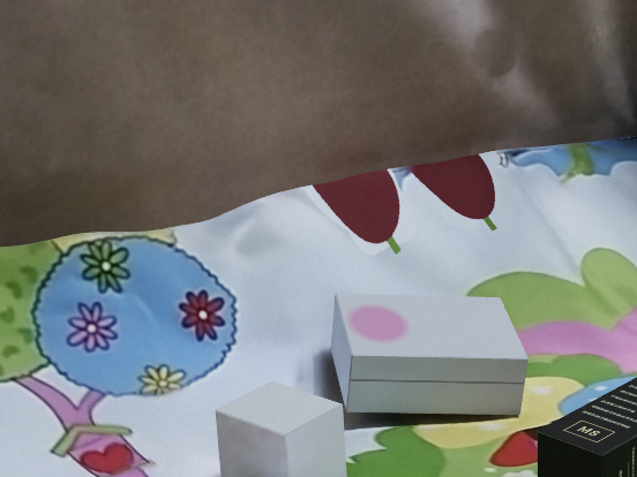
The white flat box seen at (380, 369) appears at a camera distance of 30.8 inches.
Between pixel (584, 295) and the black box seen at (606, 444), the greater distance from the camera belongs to pixel (584, 295).
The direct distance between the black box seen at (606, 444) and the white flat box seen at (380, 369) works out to 5.2 inches.
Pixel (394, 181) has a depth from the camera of 36.3 inches.
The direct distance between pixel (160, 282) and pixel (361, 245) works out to 4.3 inches.
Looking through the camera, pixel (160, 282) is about 33.8 inches away.
